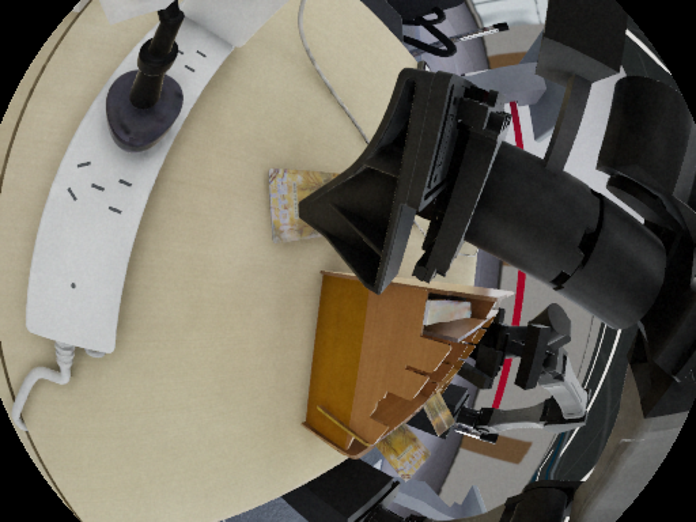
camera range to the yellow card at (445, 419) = 268 mm
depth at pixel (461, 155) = 101 mm
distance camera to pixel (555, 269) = 87 mm
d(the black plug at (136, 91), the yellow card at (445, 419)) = 391 mm
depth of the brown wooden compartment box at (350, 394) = 181 mm
